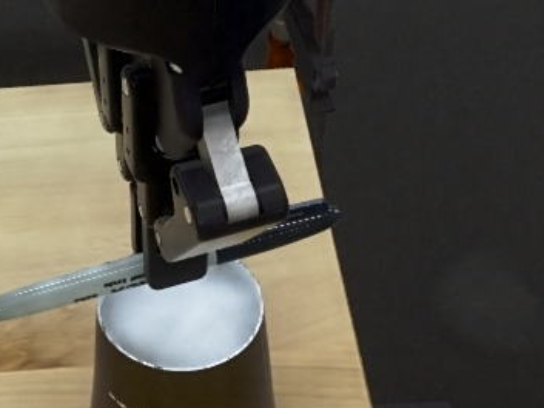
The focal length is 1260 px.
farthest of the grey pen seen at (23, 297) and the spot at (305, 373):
the spot at (305, 373)
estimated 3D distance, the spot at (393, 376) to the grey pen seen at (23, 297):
124.8 centimetres
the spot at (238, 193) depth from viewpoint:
34.9 centimetres
